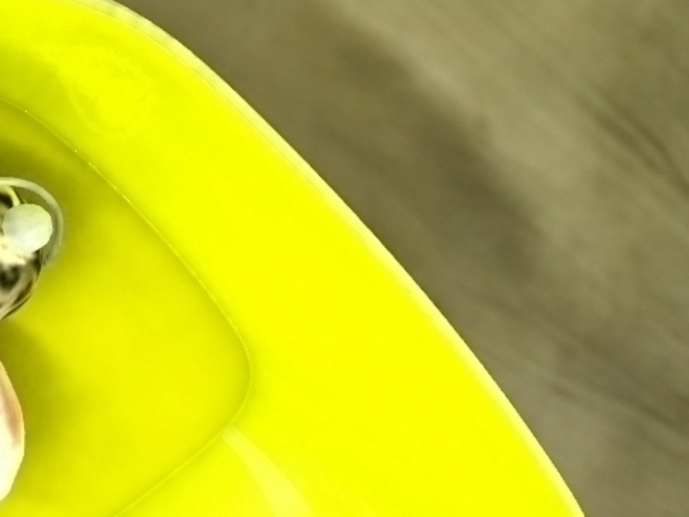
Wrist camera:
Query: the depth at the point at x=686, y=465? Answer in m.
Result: approximately 0.411 meters
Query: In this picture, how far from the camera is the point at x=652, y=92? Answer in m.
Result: approximately 0.358 meters
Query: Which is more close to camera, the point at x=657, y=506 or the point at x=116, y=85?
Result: the point at x=116, y=85
